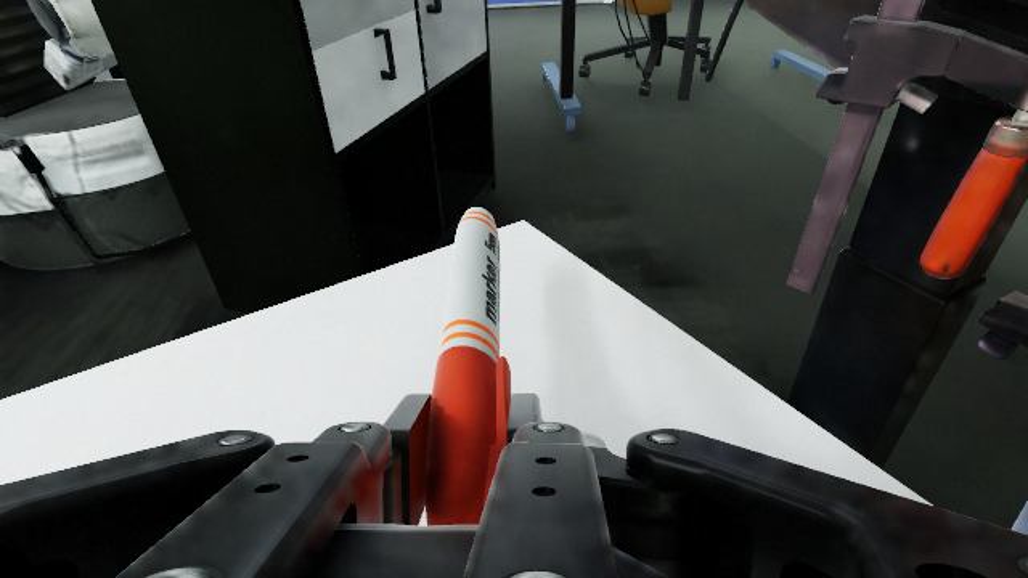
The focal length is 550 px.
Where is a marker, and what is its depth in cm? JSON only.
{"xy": [469, 304], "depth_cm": 16.3}
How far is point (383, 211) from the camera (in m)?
1.416
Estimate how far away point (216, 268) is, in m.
1.181
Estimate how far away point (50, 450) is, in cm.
18.0
